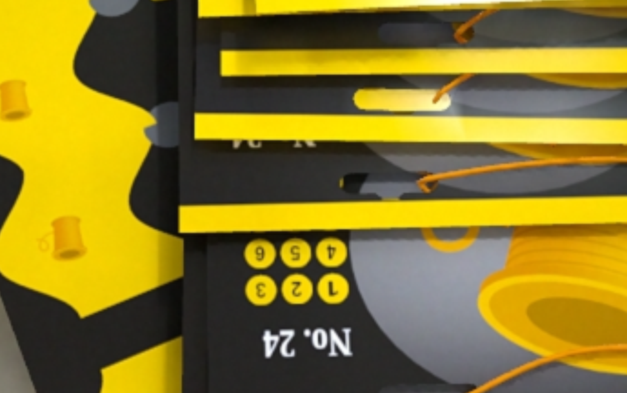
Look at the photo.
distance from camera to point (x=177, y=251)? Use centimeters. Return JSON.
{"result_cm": 30.3}
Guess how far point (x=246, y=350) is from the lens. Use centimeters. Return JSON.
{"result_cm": 27.8}
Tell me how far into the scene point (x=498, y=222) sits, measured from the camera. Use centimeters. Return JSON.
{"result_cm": 29.0}
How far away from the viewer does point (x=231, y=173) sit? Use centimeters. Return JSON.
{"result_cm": 29.0}
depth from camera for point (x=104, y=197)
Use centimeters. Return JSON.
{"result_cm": 30.7}
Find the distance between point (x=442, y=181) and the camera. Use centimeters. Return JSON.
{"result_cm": 29.3}
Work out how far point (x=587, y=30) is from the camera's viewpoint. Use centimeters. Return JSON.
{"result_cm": 30.4}
